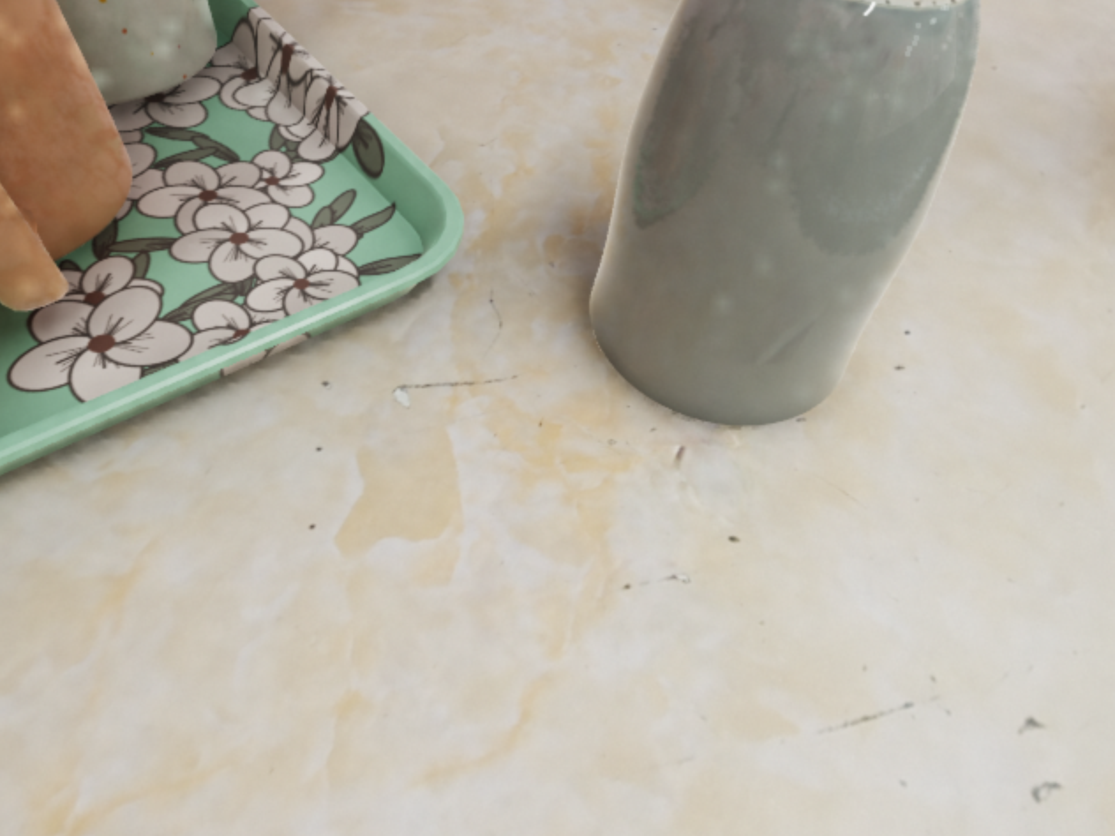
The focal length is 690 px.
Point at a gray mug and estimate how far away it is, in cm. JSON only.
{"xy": [835, 156], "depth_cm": 13.7}
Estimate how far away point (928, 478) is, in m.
0.20
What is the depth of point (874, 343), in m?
0.23
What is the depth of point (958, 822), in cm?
15.0
